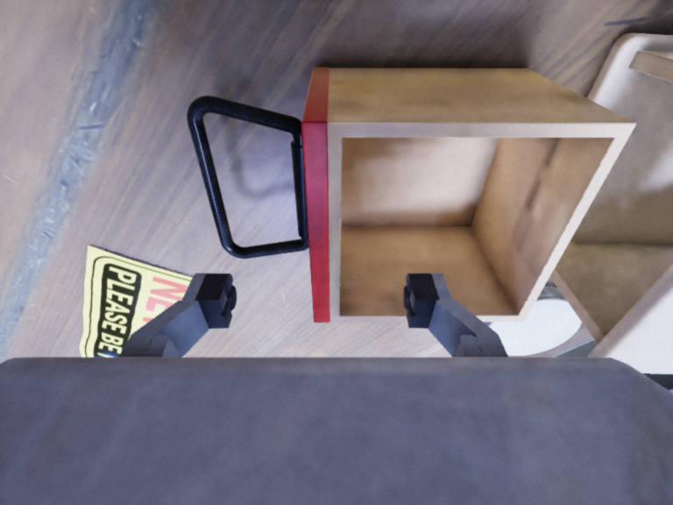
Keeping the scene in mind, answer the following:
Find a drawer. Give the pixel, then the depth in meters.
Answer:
(495, 226), 0.217 meters

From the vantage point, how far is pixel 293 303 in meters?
0.316

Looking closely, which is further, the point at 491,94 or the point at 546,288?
the point at 546,288

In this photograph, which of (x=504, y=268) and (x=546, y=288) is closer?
(x=504, y=268)

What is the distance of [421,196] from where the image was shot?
0.239 meters

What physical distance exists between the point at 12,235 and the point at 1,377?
0.236m

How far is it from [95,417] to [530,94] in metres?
0.197

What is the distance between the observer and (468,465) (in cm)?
7.8

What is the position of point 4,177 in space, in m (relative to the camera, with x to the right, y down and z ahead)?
(-0.228, -0.052, 0.231)

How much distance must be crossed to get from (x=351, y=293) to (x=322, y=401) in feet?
0.378

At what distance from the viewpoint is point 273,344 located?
357 millimetres

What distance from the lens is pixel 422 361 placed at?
0.327ft

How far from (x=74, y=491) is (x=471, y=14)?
0.784ft

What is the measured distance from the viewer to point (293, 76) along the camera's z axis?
192mm

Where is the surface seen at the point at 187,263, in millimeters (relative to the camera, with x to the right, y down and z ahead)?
(-125, 9, 283)

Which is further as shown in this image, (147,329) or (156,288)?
(156,288)

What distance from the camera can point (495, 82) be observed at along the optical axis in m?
0.165

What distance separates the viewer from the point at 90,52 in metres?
0.184
